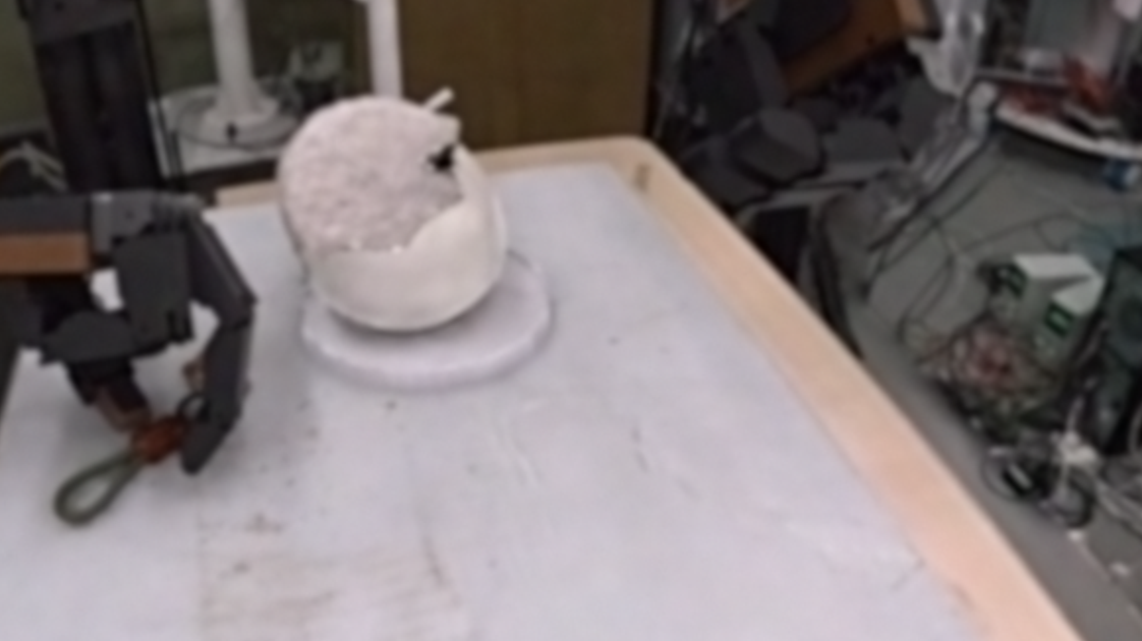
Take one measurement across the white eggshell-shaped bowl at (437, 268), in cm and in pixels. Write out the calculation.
Physical size ~ 11.7 cm
Opposite edges: (354, 318), (493, 191)
Apparent size = sqrt((493 - 354)**2 + (318 - 191)**2) = 188 px
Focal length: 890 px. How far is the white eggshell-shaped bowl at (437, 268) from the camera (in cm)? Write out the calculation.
Depth = focal length * physical size / apparent size = 890 * 11.7 / 188 = 55.4 cm
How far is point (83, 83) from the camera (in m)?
1.06
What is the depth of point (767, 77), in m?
0.41
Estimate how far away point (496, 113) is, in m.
2.22
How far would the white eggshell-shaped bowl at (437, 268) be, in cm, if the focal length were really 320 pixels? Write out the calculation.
Depth = focal length * physical size / apparent size = 320 * 11.7 / 188 = 19.9 cm
